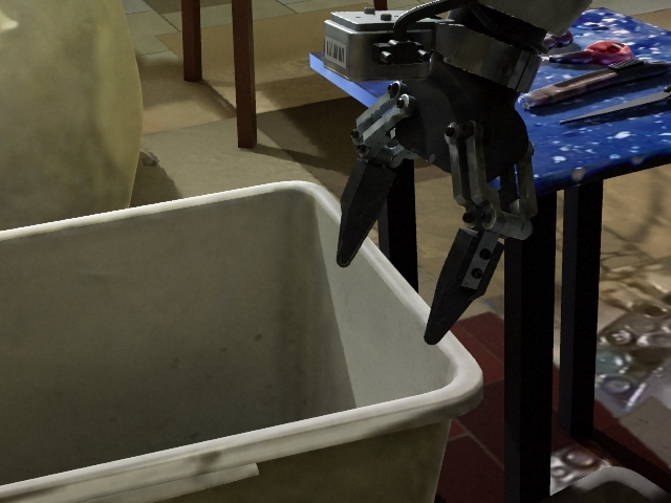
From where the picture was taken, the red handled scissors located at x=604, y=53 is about 904 mm away.
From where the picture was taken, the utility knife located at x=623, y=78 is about 857 mm away.
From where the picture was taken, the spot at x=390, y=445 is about 724 mm away.
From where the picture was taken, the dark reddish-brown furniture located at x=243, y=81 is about 1935 mm away.
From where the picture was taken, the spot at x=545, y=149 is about 760 mm away.
